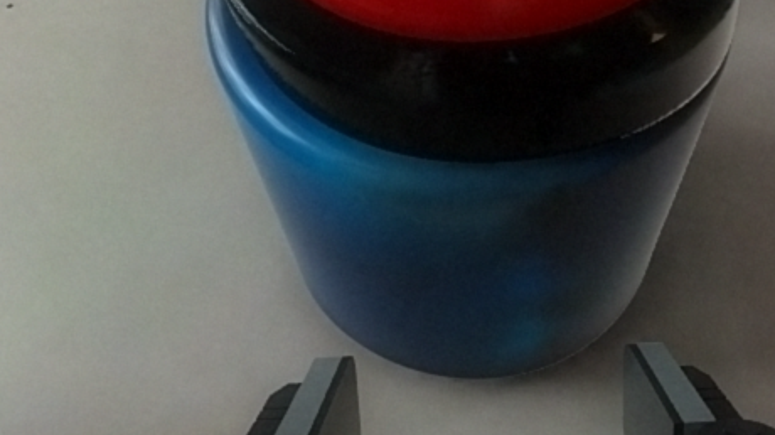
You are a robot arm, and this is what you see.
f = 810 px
[INFO] axial distance tip to pixel column 24, row 309 (inches): 2.9
[INFO] pixel column 108, row 169 up/down from approach axis (gripper frame) (inches): up 1.2
[INFO] pixel column 108, row 169 distance to camera (inches): 9.7
[INFO] pixel column 24, row 309 lateral offset from jaws (inches): left 5.0
